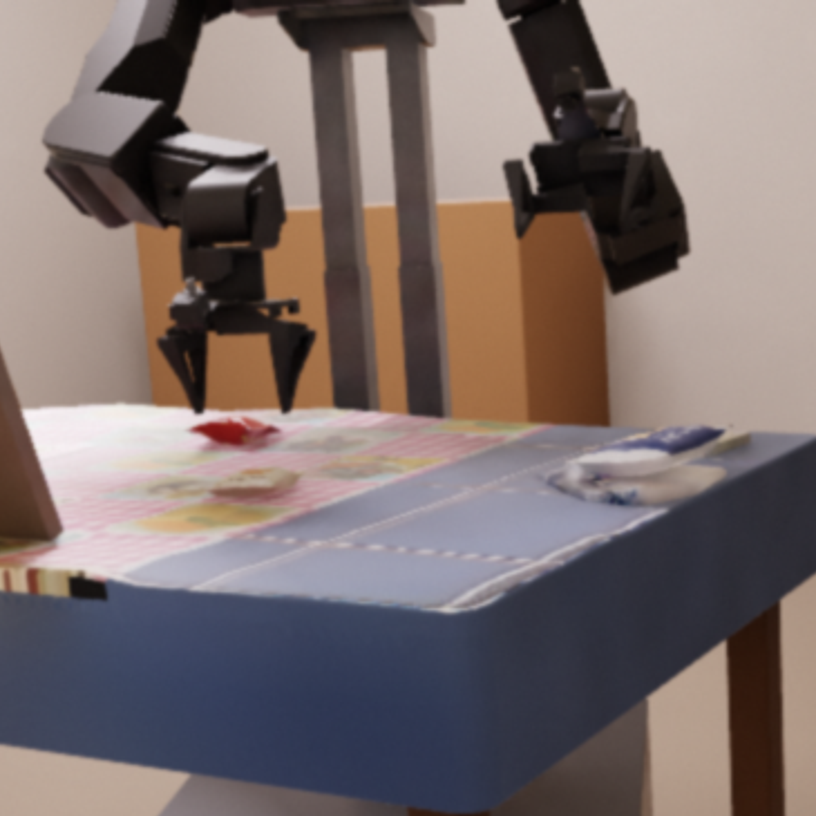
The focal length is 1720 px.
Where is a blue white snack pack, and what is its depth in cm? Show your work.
Location: (694, 441)
Endpoints: (586, 469), (723, 432)
Span in pixels = √((723 - 586)² + (469 - 432)²) = 142 px
Actual span ≈ 12.8 cm
Depth = focal length × actual span / span in pixels = 1720 × 12.8 / 142 = 155.0 cm
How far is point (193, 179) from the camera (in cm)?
160.3
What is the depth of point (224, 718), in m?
1.233
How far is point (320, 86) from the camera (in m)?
2.094
